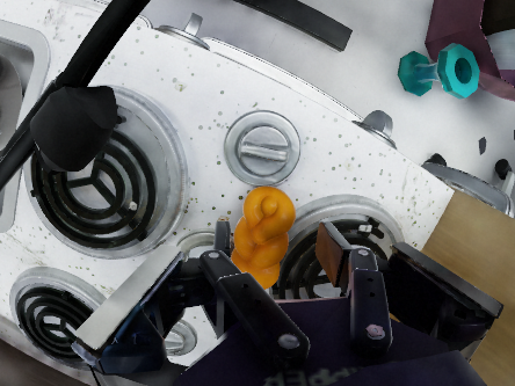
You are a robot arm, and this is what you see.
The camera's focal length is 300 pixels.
**Question:** Current distance from fingertips to point column 197, row 129? In cm, please. Leave out the unit.
**Answer:** 8.7

**Question:** Current distance from fingertips to point column 26, row 269? In cm, please. Leave out the unit.
**Answer:** 23.6

**Question:** Current distance from fingertips to point column 386, row 167? In cm, please. Leave out the unit.
**Answer:** 11.3

